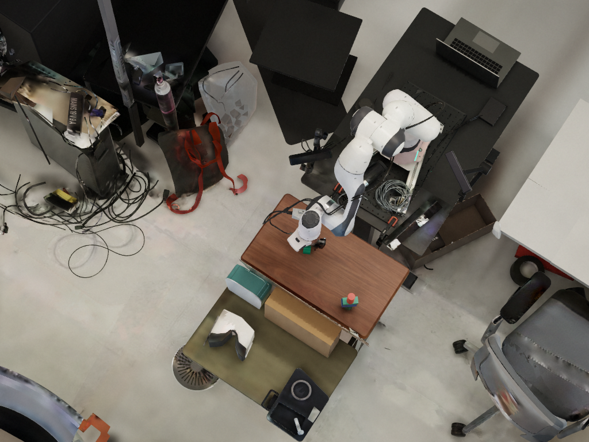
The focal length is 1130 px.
1. Which is nearer to the camera, would you say: the teal box at 248,290 or the rucksack at 201,151? Use a full sentence.
Of the teal box at 248,290 and the rucksack at 201,151, the camera is closer to the teal box.
2. What's the z-distance of the laptop at 482,45 from the camera? Use a full sentence.
The distance from the camera to the laptop at 482,45 comes out to 4.96 m.
3. I need the actual distance from the black rectangular tray at 299,414 to the rucksack at 201,151, not the on-screen one. Use a full sentence.
The real-world distance between the black rectangular tray at 299,414 and the rucksack at 201,151 is approximately 1.46 m.
4. What's the distance between the grey chair at 550,338 and the laptop at 482,45? Use a full sentence.
Measured point to point, the grey chair at 550,338 and the laptop at 482,45 are 1.31 m apart.
5. how far away is the grey chair at 550,338 from the camera in this shot
Use a full sentence.
The camera sees the grey chair at 550,338 at a depth of 4.70 m.
6. Work out how far the carton at 322,334 is from the camera's viewpoint. Use a full sentence.
The picture puts the carton at 322,334 at a depth of 4.41 m.
7. how far between the teal box at 248,290 and the carton at 322,334
Use a full sentence.
The direct distance between the teal box at 248,290 and the carton at 322,334 works out to 0.35 m.
8. distance from camera to the black rectangular tray at 299,414? Use a full sentence.
From the lens, the black rectangular tray at 299,414 is about 4.49 m away.
